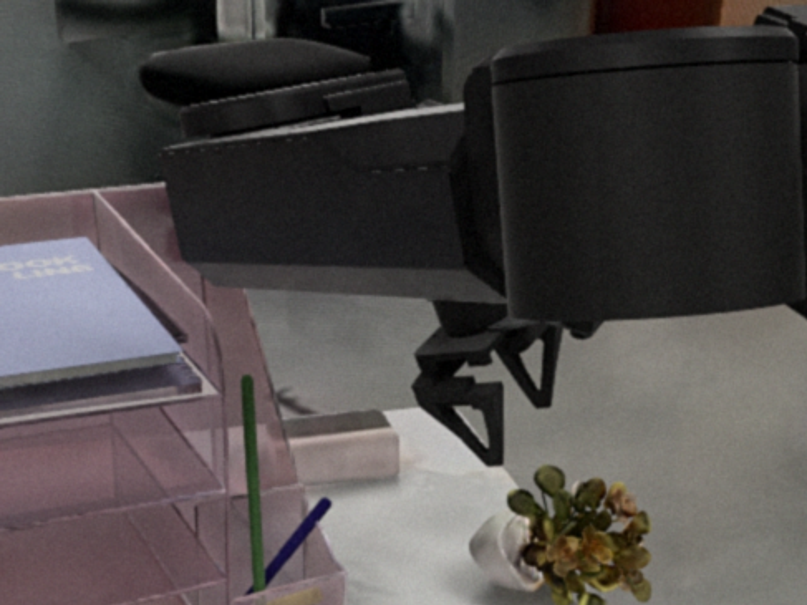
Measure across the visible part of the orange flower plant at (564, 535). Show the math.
Real size ≈ 12.3 cm
Opposite edges: (502, 510), (642, 568)
Size in pixels = √((642 - 502)² + (568 - 510)²) = 152 px
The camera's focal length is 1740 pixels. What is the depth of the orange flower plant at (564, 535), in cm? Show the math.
Depth = focal length × real size / size in pixels = 1740 × 12.3 / 152 = 140.8 cm
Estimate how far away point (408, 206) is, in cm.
76.6
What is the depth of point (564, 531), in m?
1.366
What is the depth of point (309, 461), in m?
1.567
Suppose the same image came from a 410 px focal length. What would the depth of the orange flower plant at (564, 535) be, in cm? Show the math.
Depth = focal length × real size / size in pixels = 410 × 12.3 / 152 = 33.2 cm
